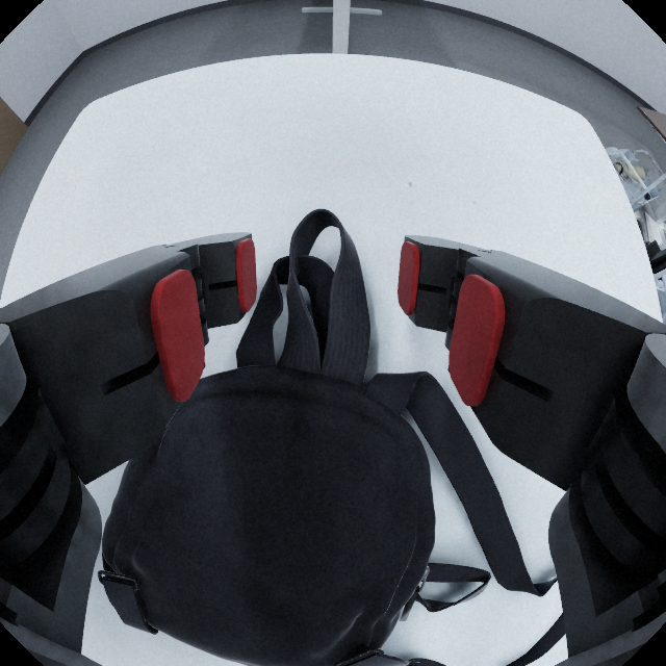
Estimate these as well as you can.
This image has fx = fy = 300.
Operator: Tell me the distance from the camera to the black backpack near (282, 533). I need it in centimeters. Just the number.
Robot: 12.8
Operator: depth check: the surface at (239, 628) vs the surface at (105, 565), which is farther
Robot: surface at (105, 565)
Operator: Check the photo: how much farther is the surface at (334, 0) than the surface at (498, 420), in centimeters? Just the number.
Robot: 72.2
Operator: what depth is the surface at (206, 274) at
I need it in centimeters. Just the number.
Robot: 12.0
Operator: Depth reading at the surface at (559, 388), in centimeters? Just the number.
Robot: 5.1
